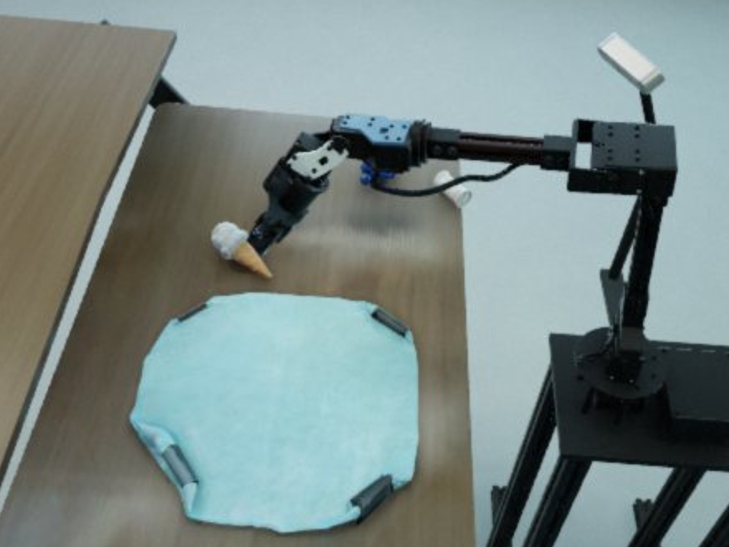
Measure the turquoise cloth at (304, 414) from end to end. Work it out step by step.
Physical size ≈ 30.9 cm
Edge pixels: (135, 403), (417, 422)
Size in the image = sqrt((417 - 135)^2 + (422 - 403)^2) = 283 px
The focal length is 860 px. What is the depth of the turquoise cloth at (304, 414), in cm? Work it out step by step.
Depth = focal length * physical size / size in the image = 860 * 30.9 / 283 = 93.9 cm
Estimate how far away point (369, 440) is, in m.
0.92
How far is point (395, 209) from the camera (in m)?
1.20
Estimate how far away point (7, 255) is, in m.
0.91
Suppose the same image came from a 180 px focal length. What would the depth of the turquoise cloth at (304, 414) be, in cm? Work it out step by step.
Depth = focal length * physical size / size in the image = 180 * 30.9 / 283 = 19.7 cm
